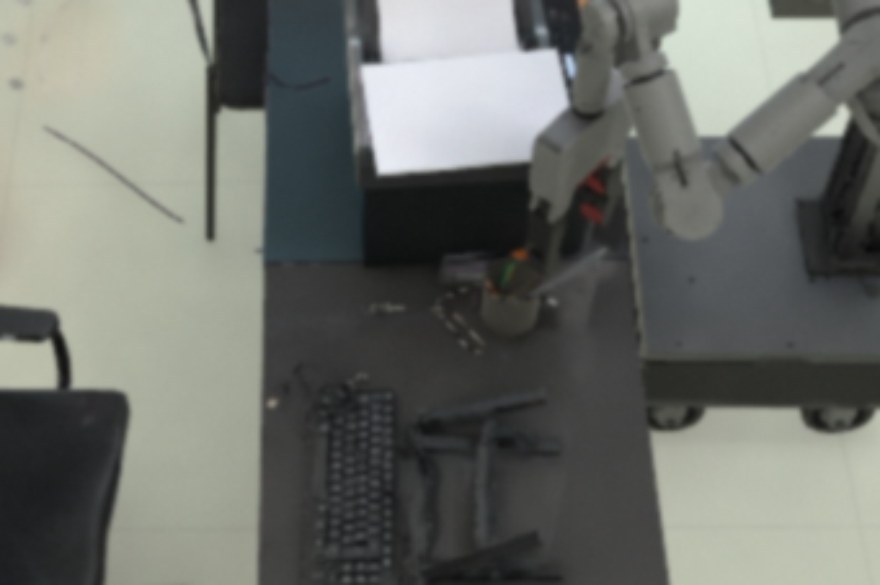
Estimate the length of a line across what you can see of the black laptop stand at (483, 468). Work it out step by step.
Physical span ≈ 26.8 cm
Edge pixels: (482, 400), (486, 579)
Span in the image = √((486 − 482)² + (579 − 400)²) = 179 px
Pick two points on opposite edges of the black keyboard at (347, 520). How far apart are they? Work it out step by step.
Physical span ≈ 13.3 cm
Edge pixels: (304, 520), (394, 520)
Span in the image = 394 − 304 = 90 px
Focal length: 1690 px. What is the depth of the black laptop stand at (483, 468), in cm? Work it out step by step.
Depth = focal length × physical span ÷ span in the image = 1690 × 26.8 ÷ 179 = 253.0 cm
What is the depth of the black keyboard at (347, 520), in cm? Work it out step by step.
Depth = focal length × physical span ÷ span in the image = 1690 × 13.3 ÷ 90 = 249.7 cm
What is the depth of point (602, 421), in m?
2.57
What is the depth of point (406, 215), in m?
2.65
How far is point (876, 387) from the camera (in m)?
3.09
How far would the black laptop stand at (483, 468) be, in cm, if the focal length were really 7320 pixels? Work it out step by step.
Depth = focal length × physical span ÷ span in the image = 7320 × 26.8 ÷ 179 = 1096.0 cm
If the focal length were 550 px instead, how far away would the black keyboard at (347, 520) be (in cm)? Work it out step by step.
Depth = focal length × physical span ÷ span in the image = 550 × 13.3 ÷ 90 = 81.3 cm
